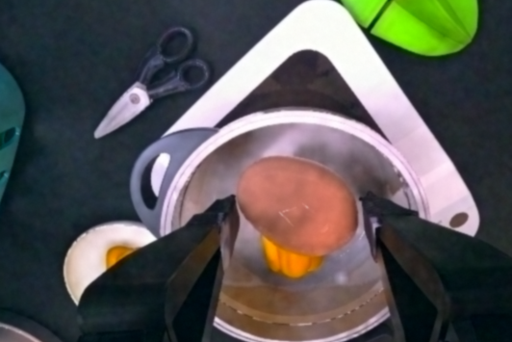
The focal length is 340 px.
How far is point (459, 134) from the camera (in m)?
0.22
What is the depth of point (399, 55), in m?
0.20
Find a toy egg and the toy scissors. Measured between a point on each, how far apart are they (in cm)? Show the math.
Toy egg: at (282, 202), depth ≈ 13.0 cm
Toy scissors: at (175, 82), depth ≈ 20.0 cm
Gap in the image plane ≈ 9.7 cm
Depth gap = 20.0 − 13.0 = 7.0 cm
Distance = √(gap in the image plane² + depth gap²) = √(9.7² + 7.0²) = 12.0 cm
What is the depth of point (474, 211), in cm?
20.4
